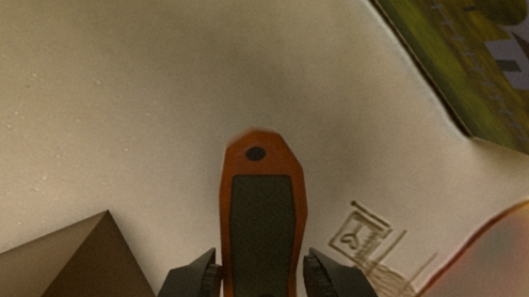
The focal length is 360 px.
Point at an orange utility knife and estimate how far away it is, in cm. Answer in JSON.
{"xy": [258, 168], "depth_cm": 12.7}
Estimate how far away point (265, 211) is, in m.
0.131
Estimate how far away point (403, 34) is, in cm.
20.6
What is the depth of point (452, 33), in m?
0.164
